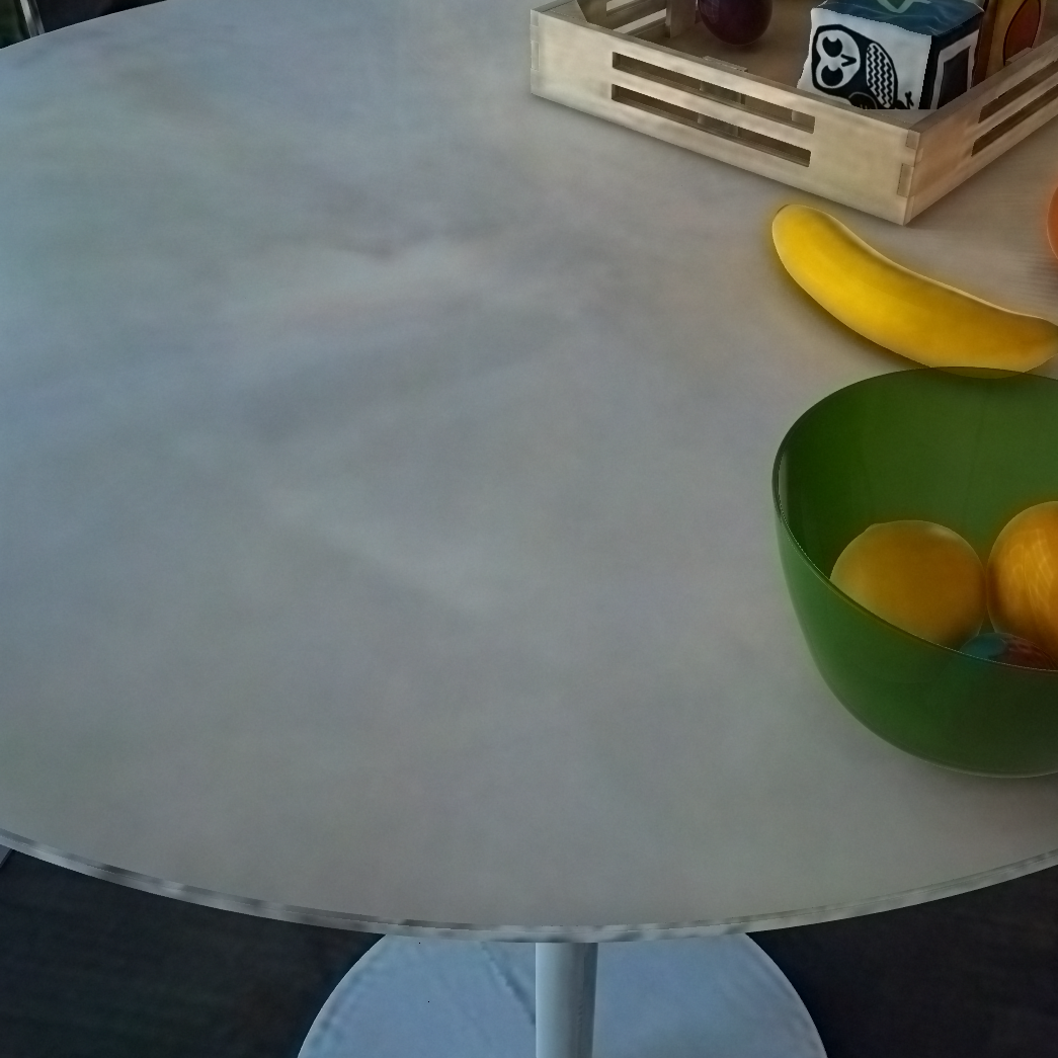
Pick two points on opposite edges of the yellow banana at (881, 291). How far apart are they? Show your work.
Physical size ≈ 15.0 cm
Opposite edges: (775, 246), (1044, 362)
Apparent size = √((1044 - 775)² + (362 - 246)²) = 293 px
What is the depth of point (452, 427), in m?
0.569
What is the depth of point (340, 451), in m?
0.553
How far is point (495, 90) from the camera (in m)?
0.861
